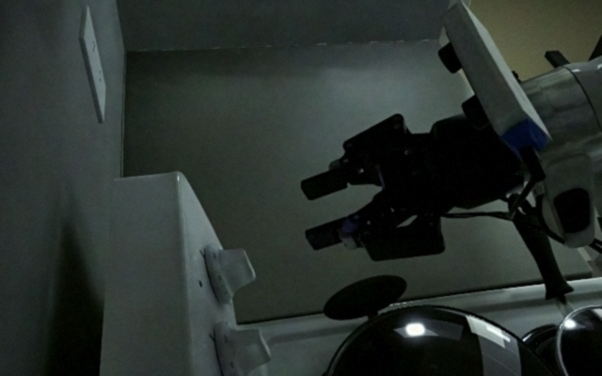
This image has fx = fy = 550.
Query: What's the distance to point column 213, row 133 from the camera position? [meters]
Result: 0.895 metres
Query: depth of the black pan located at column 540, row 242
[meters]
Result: 0.658 metres
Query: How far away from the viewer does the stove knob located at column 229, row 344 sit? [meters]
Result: 0.387 metres
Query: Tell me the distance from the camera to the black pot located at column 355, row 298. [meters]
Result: 0.559 metres
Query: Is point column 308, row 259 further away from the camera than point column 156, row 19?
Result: No
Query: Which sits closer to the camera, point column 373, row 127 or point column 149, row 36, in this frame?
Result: Point column 373, row 127
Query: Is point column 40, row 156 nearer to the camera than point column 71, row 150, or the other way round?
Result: Point column 40, row 156
